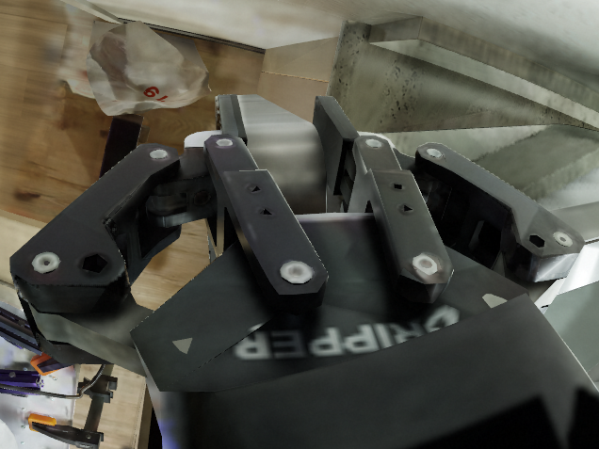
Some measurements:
How do the surface at (497, 296) and the plastic bag seen at (114, 68) compare, which is closer to the camera?
the surface at (497, 296)
How far apart are the plastic bag seen at (114, 68) and the surface at (497, 296) in real space, point to point? Say it as you would aloud.
nine hundred twenty-three millimetres
As seen in the photo, which lies farther from the camera: the surface at (250, 236) or the surface at (60, 402)?
the surface at (60, 402)
What's the camera's distance to the surface at (35, 402)? Say it as you would aloud.
five hundred five millimetres
